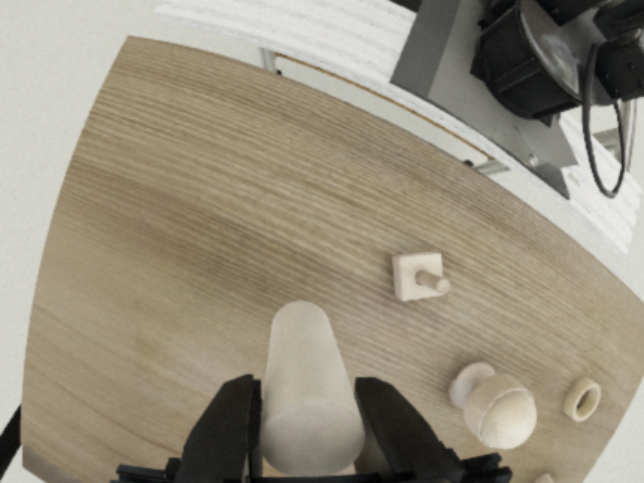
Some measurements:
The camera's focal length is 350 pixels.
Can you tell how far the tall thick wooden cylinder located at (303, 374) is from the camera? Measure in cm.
Its depth is about 9.4 cm.
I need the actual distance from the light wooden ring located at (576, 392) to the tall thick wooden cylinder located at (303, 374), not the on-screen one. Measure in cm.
About 31.1 cm apart.
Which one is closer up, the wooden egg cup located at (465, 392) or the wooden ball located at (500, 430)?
The wooden ball is closer.
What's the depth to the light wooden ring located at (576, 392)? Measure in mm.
The light wooden ring located at (576, 392) sits about 248 mm away.
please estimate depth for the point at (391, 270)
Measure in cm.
That's 23.7 cm.
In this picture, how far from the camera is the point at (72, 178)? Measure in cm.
Looks like 21.4 cm.
